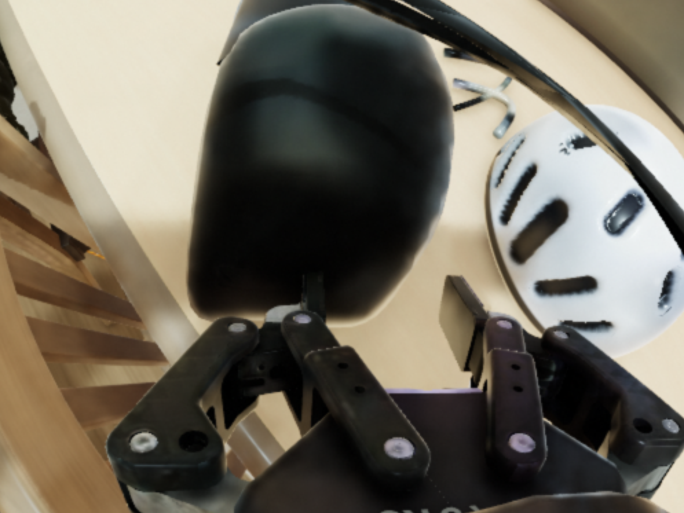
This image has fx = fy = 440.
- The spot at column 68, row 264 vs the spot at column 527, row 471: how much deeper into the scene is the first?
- 50.8 centimetres.
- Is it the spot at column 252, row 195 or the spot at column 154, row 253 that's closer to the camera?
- The spot at column 252, row 195.
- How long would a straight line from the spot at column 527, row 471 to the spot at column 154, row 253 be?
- 24.0 centimetres.
